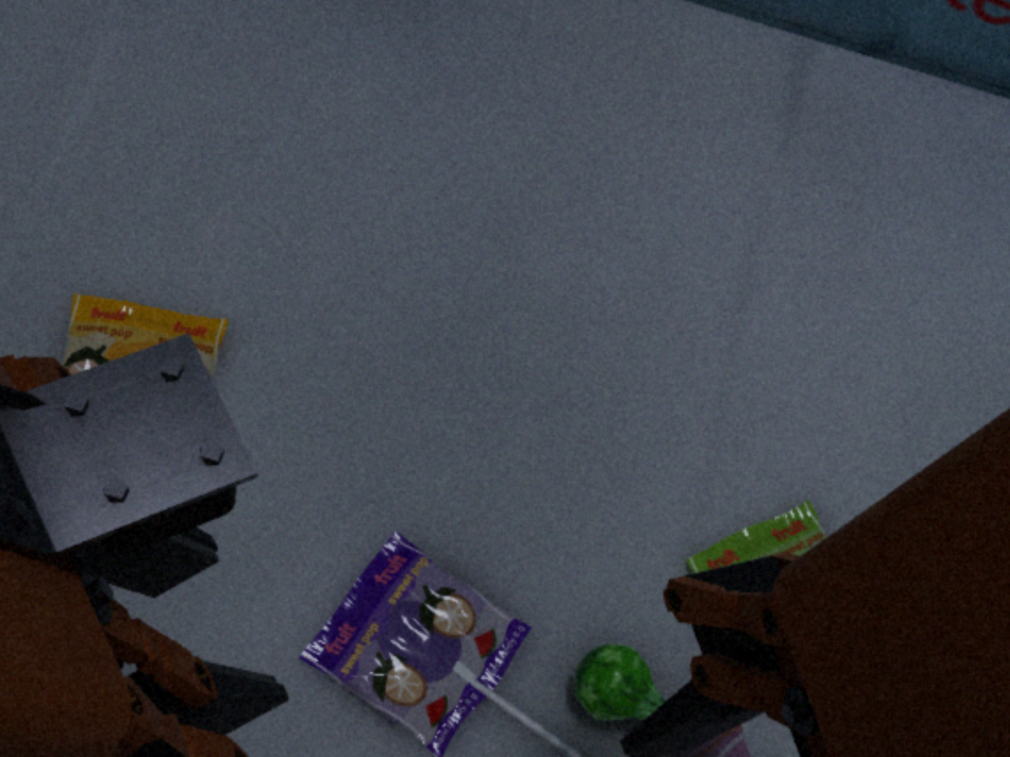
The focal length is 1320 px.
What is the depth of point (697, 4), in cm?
56.0
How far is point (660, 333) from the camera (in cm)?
50.9
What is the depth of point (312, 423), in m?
0.49
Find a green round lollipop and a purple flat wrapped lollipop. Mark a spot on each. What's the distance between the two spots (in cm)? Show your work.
Green round lollipop: at (621, 685), depth ≈ 43.8 cm
Purple flat wrapped lollipop: at (425, 664), depth ≈ 45.5 cm
Offset across the image ≈ 6.5 cm
Depth offset = 45.5 − 43.8 = 1.7 cm
Straight-line distance = √(offset across the image² + depth offset²) = √(6.5² + 1.7²) = 6.7 cm
